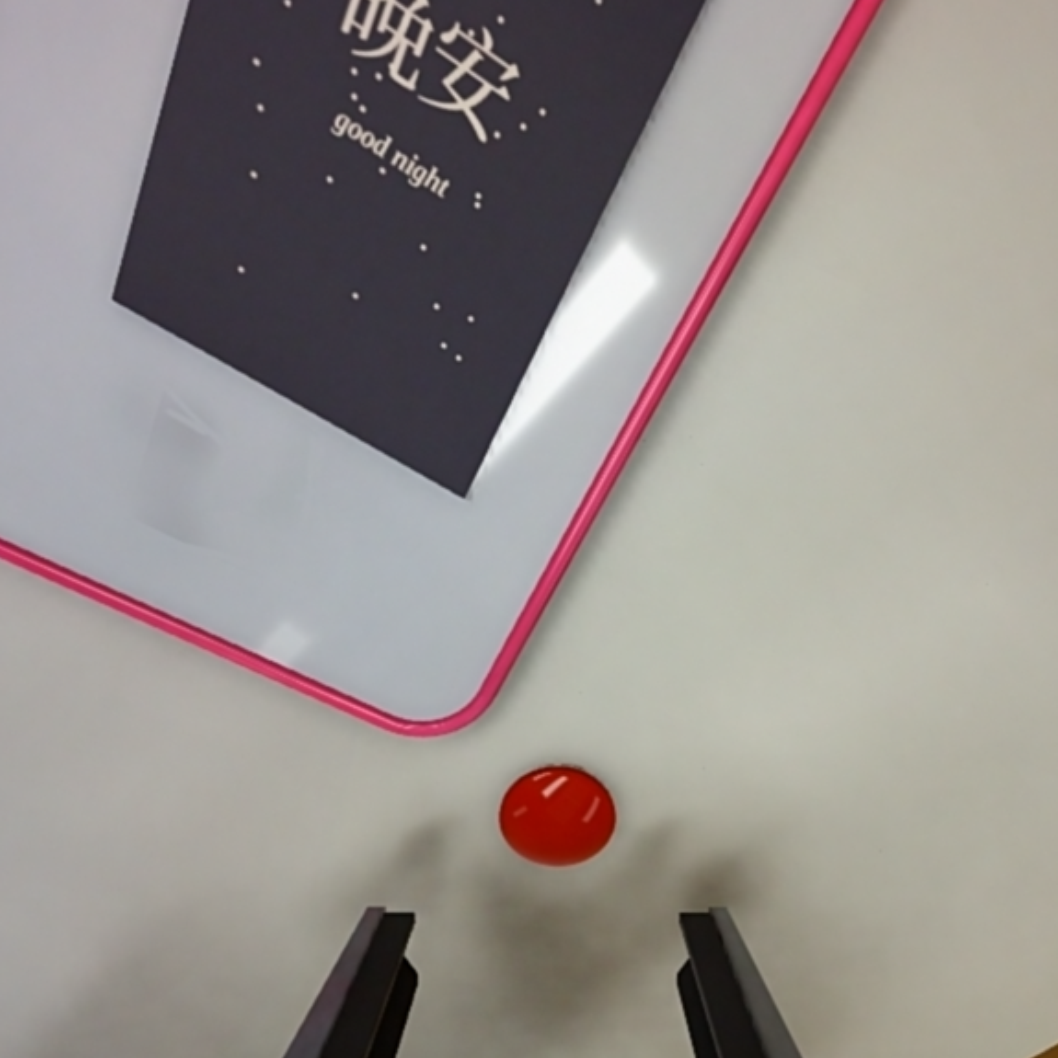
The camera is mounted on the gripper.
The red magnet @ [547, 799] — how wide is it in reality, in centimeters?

Around 4 cm, I'd say.

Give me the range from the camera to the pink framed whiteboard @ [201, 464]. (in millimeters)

Around 109 mm.

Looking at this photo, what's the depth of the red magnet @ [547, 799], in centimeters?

Estimated at 13 cm.

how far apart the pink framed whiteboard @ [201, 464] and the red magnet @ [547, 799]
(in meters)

approx 0.14 m

